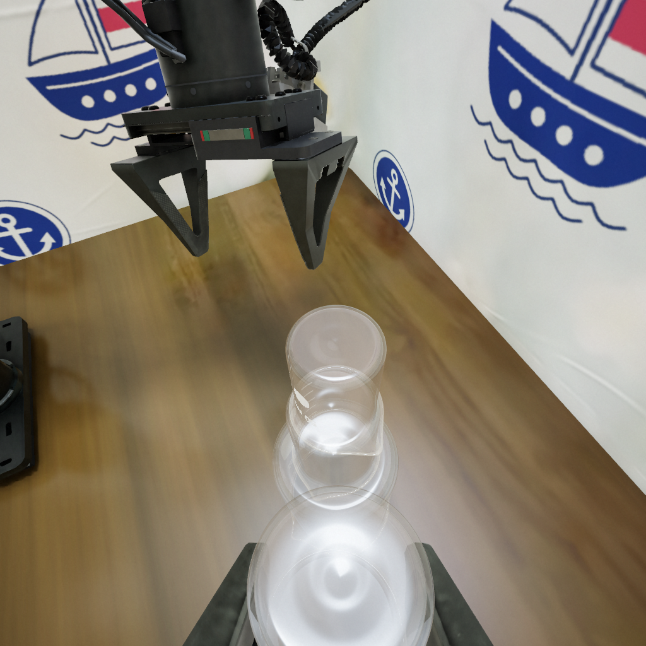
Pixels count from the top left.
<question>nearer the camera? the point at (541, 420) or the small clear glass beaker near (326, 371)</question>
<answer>the small clear glass beaker near (326, 371)</answer>
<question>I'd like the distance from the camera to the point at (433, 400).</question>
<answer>about 420 millimetres</answer>
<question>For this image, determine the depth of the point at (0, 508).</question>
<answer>about 380 millimetres</answer>
